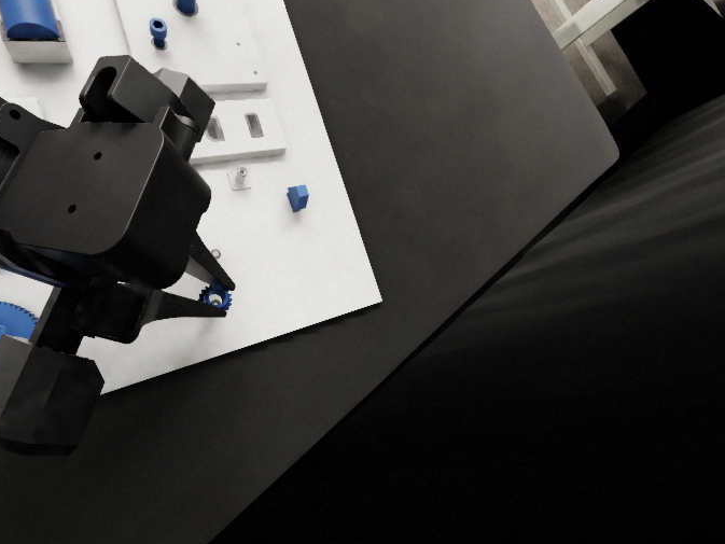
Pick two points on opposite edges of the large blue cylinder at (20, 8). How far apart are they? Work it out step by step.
Real size ≈ 3.4 cm
Edges: (1, 14), (50, 1)
Apparent size = √((50 − 1)² + (14 − 1)²) = 51 px
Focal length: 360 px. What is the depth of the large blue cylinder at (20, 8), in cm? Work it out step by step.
Depth = focal length × real size ÷ apparent size = 360 × 3.4 ÷ 51 = 24.0 cm
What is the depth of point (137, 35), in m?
0.29
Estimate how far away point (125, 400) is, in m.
0.26
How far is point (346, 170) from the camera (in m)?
0.36
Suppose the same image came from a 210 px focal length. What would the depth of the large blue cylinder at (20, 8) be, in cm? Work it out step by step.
Depth = focal length × real size ÷ apparent size = 210 × 3.4 ÷ 51 = 14.0 cm
